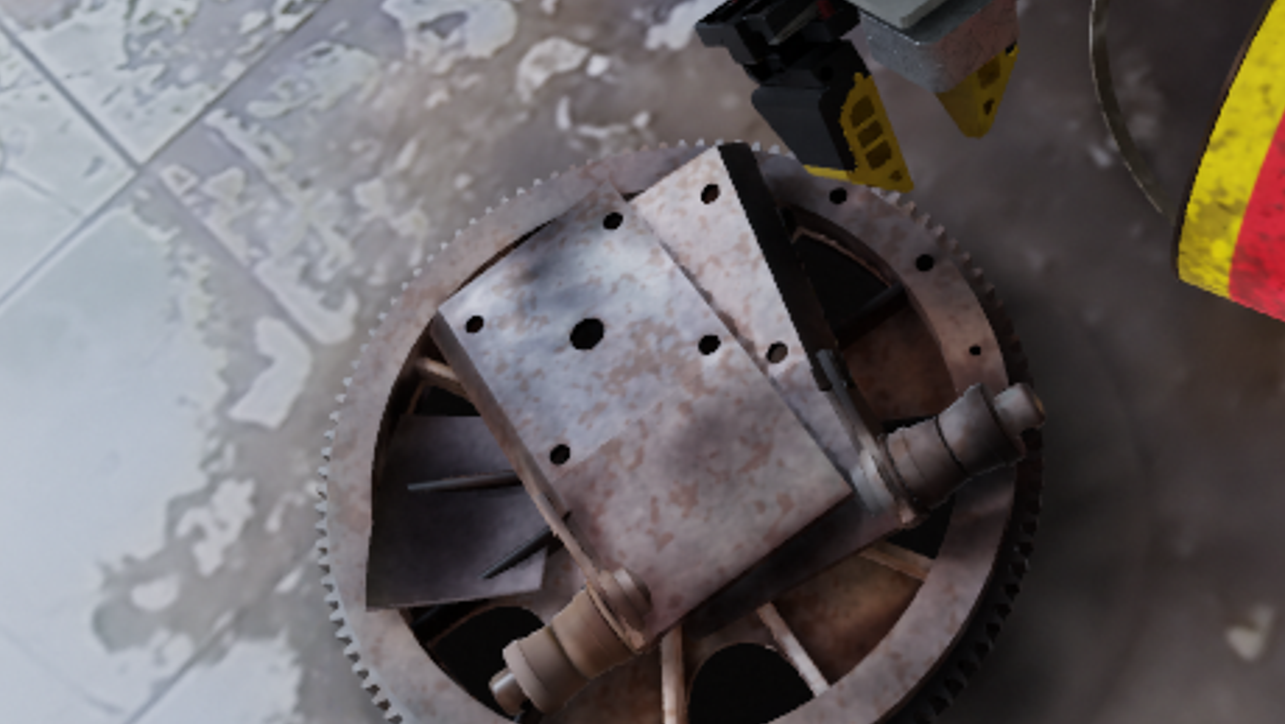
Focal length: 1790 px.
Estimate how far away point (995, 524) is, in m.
0.716
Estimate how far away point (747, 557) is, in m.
0.716
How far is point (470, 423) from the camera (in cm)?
81.8
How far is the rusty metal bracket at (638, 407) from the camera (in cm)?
75.6
